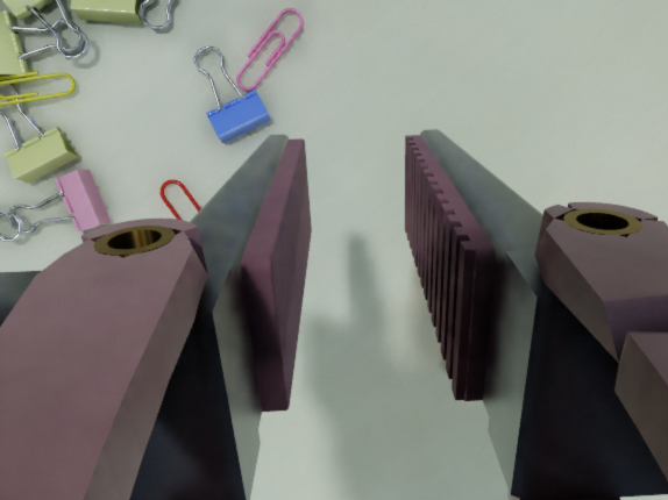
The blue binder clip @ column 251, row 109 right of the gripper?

no

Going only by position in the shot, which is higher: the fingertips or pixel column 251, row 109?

pixel column 251, row 109

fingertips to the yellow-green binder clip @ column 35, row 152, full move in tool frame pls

left: 4.1 inches, down: 0.4 inches, forward: 3.2 inches

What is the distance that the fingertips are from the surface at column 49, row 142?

roughly 5.1 inches

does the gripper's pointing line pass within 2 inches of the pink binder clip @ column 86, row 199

no

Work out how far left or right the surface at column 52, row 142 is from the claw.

left: 3.9 inches

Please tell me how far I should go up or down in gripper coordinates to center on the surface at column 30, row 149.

down: 0.4 inches

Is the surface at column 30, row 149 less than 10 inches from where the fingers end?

yes

